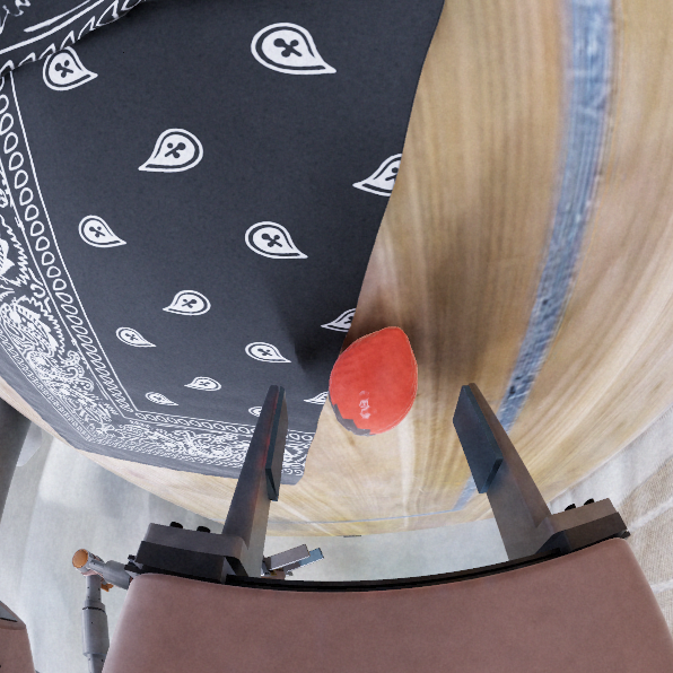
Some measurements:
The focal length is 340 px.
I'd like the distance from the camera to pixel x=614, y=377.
7.9 inches
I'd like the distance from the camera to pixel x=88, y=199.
3.7 inches
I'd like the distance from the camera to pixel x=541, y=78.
2.7 inches
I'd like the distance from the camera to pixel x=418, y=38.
2.5 inches
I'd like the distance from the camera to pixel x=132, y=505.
38.1 inches
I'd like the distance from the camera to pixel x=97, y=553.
33.5 inches
